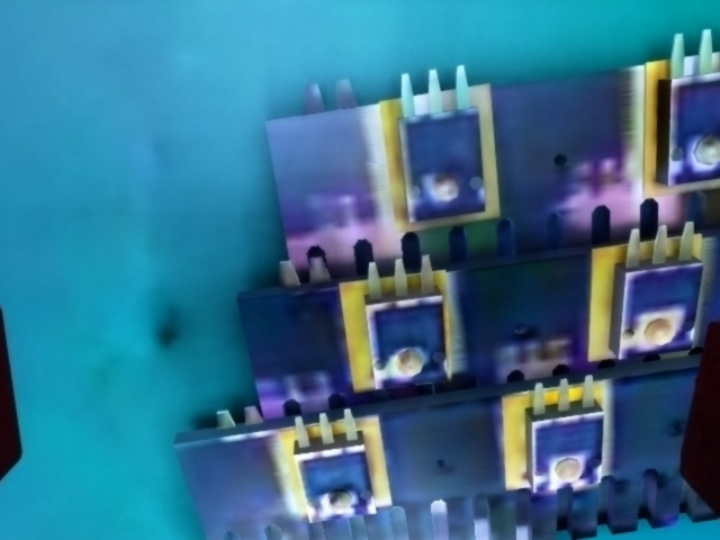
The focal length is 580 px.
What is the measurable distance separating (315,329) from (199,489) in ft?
0.17

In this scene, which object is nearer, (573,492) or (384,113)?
(384,113)

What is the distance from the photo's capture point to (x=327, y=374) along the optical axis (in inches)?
5.20

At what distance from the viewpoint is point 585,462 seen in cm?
13.5

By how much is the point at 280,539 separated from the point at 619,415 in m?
0.09

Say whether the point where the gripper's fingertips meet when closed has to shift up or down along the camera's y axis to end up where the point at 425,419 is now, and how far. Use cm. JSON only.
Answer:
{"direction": "down", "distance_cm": 1.9}

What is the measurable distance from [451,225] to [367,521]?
0.254ft

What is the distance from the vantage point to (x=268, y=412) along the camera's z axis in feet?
0.44

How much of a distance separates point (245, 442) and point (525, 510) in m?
0.08

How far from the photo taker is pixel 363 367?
131 mm

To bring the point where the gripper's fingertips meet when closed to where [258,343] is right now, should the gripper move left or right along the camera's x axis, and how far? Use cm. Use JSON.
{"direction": "left", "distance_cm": 2.1}

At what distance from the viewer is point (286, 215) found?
0.12 meters

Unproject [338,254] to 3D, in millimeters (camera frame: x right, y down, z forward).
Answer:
(-5, -3, 128)

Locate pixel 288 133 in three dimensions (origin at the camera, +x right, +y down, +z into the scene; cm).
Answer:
(-1.5, -2.8, 12.0)

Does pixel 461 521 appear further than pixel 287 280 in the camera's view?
Yes

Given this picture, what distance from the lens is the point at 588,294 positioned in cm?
12.8

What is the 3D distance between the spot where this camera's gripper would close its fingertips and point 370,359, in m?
0.06

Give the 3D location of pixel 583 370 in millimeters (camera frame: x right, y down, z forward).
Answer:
(52, 23, 136)

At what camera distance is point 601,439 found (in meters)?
0.13

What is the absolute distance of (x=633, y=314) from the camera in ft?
0.41

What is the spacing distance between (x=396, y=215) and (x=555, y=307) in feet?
0.13

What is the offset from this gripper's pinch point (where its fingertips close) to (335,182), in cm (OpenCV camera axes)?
(-0.4, -3.4, 5.0)

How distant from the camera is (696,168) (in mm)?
121

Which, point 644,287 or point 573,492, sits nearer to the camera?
point 644,287

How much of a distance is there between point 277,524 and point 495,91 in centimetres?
11.4
